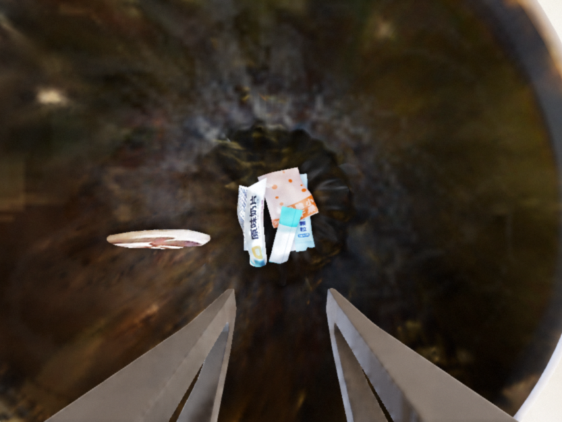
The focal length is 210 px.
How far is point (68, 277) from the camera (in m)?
0.13
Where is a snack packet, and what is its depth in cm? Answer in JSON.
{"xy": [290, 190], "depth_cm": 25.4}
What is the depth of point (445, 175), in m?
0.14
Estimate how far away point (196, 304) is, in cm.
21.7
